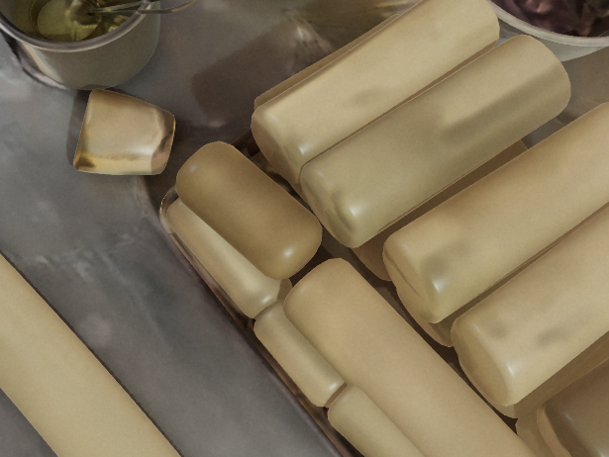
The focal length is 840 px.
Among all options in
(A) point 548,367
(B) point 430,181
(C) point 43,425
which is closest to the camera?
(A) point 548,367

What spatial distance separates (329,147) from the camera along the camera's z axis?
481 millimetres

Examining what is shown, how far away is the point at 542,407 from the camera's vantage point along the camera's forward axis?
1.448 ft

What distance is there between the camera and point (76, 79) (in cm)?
60.4

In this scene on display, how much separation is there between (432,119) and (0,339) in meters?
0.291

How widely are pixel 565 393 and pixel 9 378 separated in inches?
12.67

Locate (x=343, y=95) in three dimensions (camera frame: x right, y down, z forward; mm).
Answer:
(22, -77, 485)

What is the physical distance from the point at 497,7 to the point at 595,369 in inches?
10.04

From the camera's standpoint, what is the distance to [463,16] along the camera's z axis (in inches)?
20.03

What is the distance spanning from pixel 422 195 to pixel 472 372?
102 millimetres

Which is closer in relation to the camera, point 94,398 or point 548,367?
point 548,367

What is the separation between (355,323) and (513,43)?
193mm

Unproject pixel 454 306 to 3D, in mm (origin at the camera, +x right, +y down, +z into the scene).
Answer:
(80, 42, 451)

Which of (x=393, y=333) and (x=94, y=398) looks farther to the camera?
(x=94, y=398)

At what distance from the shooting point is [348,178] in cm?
46.0

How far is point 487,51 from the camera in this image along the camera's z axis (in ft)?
1.679

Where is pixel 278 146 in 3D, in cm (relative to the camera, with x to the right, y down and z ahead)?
(-1.5, -4.7, 48.7)

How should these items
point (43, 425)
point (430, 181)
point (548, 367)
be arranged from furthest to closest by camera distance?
1. point (43, 425)
2. point (430, 181)
3. point (548, 367)

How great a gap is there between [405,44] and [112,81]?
0.231 m

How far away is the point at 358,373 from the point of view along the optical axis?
469mm

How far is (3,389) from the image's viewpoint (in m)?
0.515

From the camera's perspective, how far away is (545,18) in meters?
0.609

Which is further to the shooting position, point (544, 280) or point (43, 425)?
point (43, 425)
